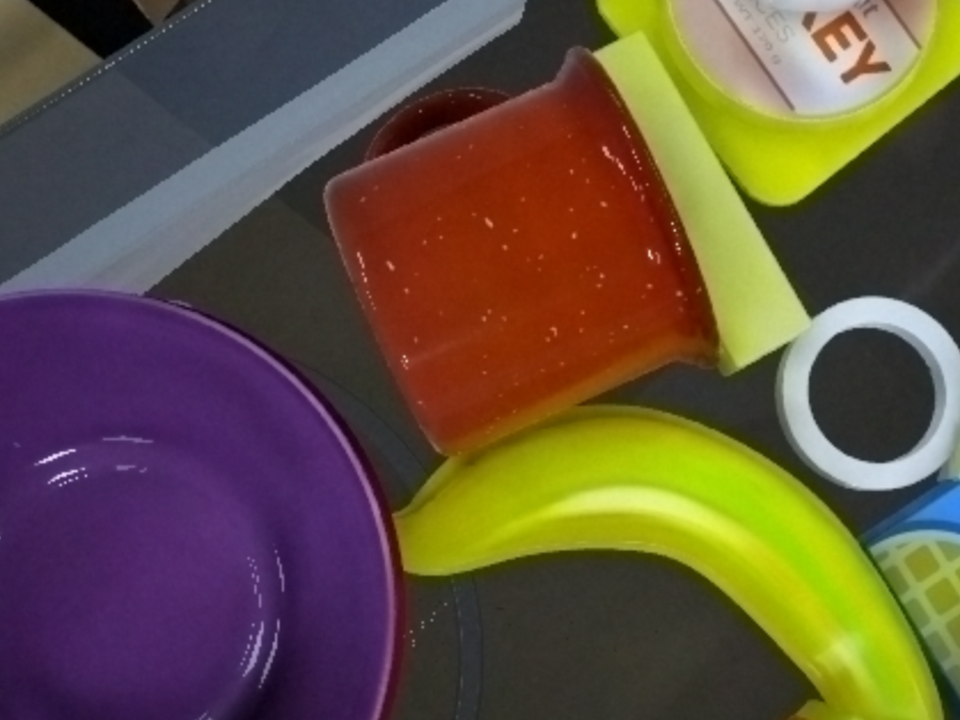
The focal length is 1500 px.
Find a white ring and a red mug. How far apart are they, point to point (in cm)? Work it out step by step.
White ring: at (846, 471), depth ≈ 42.9 cm
Red mug: at (532, 223), depth ≈ 35.9 cm
Offset across the image ≈ 11.0 cm
Depth offset = 42.9 − 35.9 = 7.0 cm
Total distance = √(offset across the image² + depth offset²) = √(11.0² + 7.0²) = 13.0 cm
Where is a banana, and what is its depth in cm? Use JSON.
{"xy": [793, 595], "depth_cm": 40.3}
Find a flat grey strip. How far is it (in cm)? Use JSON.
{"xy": [136, 255], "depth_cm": 41.1}
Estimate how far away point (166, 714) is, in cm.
40.6
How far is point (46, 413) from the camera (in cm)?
40.3
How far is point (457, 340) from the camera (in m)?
0.359
